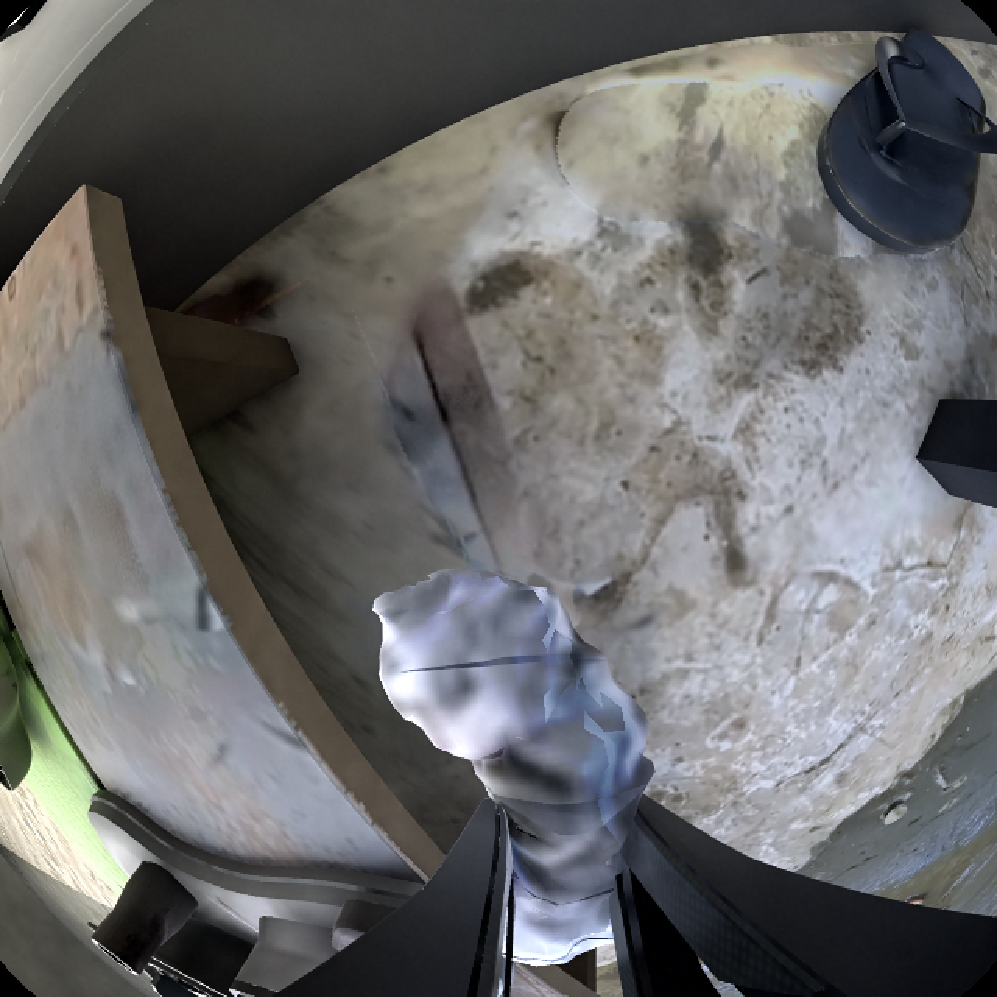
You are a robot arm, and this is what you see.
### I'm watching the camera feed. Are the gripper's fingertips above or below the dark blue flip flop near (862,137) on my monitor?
below

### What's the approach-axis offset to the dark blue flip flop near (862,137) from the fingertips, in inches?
4.1 inches

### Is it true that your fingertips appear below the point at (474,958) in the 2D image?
no

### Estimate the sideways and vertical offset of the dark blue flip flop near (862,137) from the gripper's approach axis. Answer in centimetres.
right by 20.1 centimetres and up by 26.2 centimetres

